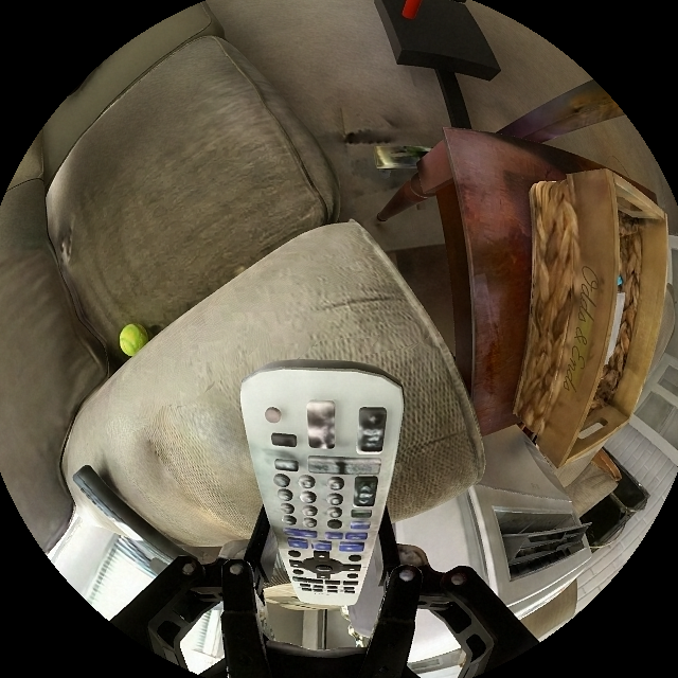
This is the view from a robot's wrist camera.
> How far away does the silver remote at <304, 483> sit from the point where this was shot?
0.08 m
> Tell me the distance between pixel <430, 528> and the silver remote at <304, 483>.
0.25 m
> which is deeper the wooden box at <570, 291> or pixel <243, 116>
pixel <243, 116>
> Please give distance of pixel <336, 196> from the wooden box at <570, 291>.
0.35 m
